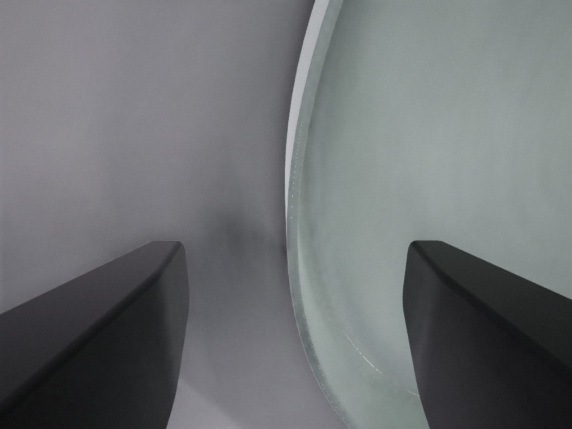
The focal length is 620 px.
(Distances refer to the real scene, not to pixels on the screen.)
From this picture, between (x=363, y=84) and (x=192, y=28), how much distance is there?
1.16 inches

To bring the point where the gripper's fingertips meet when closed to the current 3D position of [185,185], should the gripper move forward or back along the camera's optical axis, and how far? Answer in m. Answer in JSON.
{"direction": "forward", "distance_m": 0.020}

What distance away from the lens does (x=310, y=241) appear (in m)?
0.112

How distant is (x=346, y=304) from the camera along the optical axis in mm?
125

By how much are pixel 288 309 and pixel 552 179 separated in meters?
0.063

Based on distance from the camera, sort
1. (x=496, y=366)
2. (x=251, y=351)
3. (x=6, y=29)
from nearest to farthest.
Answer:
(x=496, y=366) < (x=6, y=29) < (x=251, y=351)

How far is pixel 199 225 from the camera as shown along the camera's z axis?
10.6 cm

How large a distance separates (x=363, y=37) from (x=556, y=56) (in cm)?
4.2

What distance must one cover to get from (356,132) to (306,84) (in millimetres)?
30

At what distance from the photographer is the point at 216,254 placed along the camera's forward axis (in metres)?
0.111

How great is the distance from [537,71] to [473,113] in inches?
0.57

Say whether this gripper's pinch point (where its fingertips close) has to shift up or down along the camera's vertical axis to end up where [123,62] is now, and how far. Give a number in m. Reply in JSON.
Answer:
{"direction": "up", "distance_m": 0.028}

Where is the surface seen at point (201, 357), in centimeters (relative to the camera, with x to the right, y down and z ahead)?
(-1.7, 2.8, 12.1)

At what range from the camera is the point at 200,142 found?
0.324 ft

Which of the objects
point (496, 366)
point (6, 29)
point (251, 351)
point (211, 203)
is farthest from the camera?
point (251, 351)

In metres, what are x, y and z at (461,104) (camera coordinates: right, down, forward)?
(0.032, -0.020, 0.112)

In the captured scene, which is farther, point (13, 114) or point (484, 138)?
point (484, 138)

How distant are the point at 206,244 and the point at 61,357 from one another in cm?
6.5

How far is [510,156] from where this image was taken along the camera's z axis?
4.83 inches

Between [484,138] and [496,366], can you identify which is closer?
[496,366]

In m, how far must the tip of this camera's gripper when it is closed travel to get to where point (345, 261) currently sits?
0.039

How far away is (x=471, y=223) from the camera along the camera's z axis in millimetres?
128

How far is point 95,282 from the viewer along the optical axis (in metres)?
0.060

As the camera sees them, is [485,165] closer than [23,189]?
No

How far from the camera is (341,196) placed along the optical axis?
11.1cm

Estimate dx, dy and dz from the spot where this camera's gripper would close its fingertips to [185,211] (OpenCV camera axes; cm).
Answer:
(-1.8, -0.7, 2.3)

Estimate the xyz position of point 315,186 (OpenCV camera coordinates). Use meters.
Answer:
(0.005, -0.005, 0.107)
